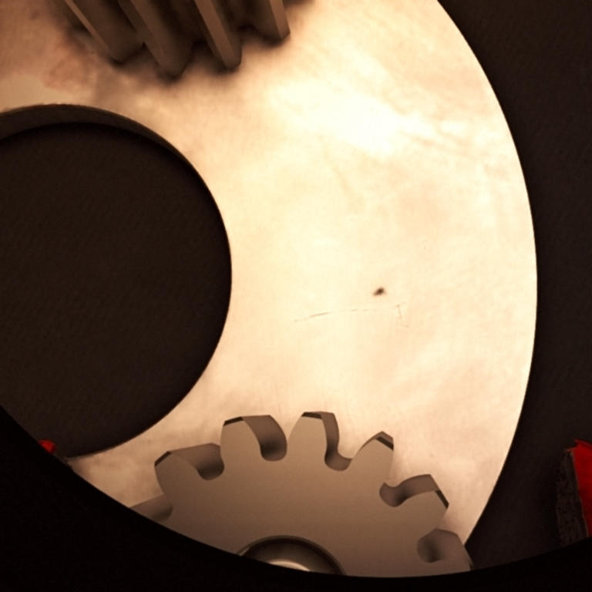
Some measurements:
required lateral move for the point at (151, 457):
left
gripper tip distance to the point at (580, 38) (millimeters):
81
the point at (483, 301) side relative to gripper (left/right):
right
